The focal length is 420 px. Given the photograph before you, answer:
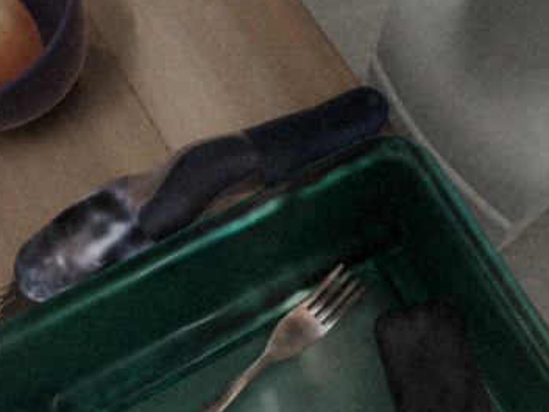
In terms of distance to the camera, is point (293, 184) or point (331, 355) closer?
point (293, 184)

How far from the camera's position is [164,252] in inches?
8.27

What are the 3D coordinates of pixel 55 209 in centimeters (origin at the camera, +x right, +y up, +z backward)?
(-13.8, -0.9, -31.9)

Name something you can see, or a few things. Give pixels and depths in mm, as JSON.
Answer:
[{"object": "fork", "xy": [306, 325], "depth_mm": 248}]

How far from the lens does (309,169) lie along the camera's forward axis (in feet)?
0.708

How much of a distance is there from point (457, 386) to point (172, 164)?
195 mm

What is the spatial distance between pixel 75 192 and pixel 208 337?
138 millimetres

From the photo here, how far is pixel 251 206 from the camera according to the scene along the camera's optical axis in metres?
0.212

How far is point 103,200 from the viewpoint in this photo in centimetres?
25.9

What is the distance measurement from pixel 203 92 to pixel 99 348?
0.191 metres

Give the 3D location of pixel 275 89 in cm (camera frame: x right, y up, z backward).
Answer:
(0.6, 7.9, -33.3)

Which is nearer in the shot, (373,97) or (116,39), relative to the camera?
(373,97)

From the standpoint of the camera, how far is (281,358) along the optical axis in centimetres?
23.7

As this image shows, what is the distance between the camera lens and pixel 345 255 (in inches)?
10.46

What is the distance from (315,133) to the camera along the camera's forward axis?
270 millimetres

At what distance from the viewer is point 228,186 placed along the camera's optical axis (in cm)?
24.7

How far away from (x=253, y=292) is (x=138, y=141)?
0.139 meters

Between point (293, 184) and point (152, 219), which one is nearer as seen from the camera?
point (293, 184)
